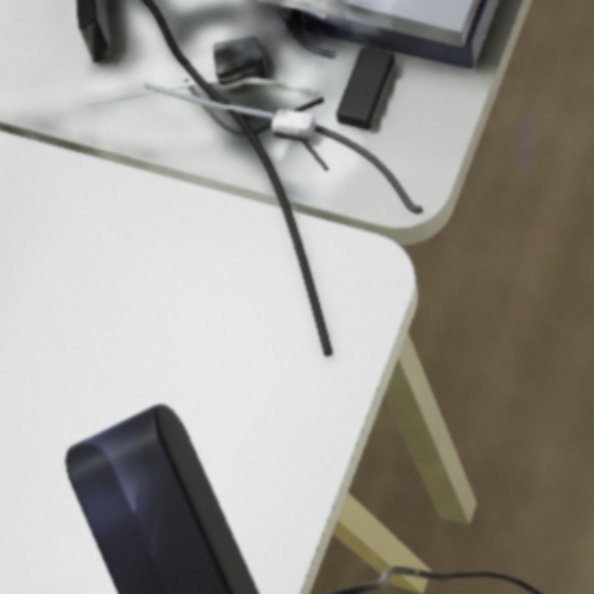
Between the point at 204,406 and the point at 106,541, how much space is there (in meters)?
0.413

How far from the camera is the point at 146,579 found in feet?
1.656

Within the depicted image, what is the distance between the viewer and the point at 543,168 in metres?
1.779

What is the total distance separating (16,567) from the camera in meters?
0.894

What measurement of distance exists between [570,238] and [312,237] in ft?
2.733

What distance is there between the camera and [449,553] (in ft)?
5.230

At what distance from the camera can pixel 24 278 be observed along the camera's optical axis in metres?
0.978

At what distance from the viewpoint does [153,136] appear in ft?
3.322

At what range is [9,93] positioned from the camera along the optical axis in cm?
104.5

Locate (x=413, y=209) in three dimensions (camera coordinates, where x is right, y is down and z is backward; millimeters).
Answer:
(75, -56, -955)

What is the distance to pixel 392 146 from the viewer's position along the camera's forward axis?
983 millimetres

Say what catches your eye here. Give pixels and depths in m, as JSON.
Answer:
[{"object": "black rectangular block", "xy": [375, 84], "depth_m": 0.990}]

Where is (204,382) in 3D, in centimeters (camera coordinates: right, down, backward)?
(-5.7, 5.3, -92.8)

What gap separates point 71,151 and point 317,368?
0.790ft
